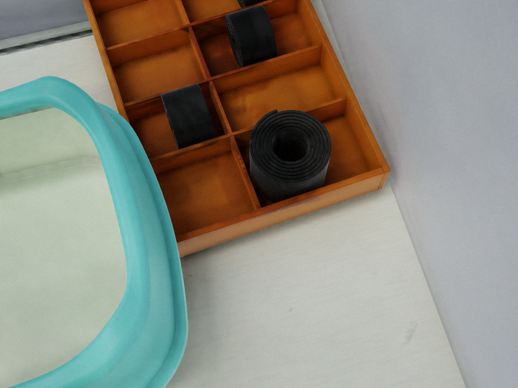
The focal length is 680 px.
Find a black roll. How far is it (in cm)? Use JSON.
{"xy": [193, 123], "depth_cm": 72.3}
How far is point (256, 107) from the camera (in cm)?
79.3
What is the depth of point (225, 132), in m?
0.773
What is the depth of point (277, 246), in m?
0.739
